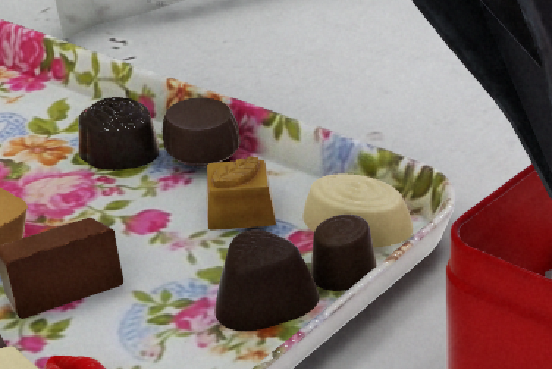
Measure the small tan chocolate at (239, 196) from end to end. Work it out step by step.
True size: about 2.3 cm
Edge pixels: (236, 160), (242, 227)
Size in the image = sqrt((242 - 236)^2 + (227 - 160)^2) = 67 px
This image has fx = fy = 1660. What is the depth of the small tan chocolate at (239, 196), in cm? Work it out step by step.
Depth = focal length * true size / size in the image = 1660 * 2.3 / 67 = 57.0 cm
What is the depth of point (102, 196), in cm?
57.2
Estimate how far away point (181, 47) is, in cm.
66.9
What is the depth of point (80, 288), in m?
0.52
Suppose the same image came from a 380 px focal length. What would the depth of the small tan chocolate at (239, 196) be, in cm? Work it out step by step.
Depth = focal length * true size / size in the image = 380 * 2.3 / 67 = 13.0 cm
